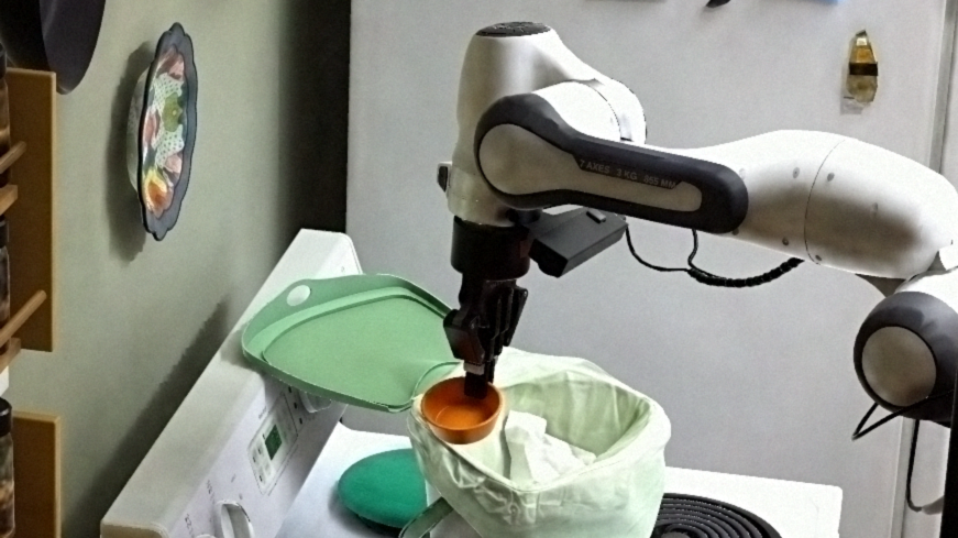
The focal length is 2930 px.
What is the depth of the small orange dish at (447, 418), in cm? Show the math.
Actual span: about 7.6 cm
Edges: (421, 401), (497, 419)
Apparent span = sqrt((497 - 421)^2 + (419 - 401)^2) = 78 px
Depth = focal length * actual span / apparent span = 2930 * 7.6 / 78 = 285.5 cm
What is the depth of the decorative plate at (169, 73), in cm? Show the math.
Actual span: about 20.5 cm
Edges: (150, 233), (173, 24)
Apparent span = sqrt((173 - 150)^2 + (233 - 24)^2) = 210 px
Depth = focal length * actual span / apparent span = 2930 * 20.5 / 210 = 286.0 cm
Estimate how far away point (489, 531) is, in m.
2.826
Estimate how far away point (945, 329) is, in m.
2.375
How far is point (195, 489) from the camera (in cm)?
270.3
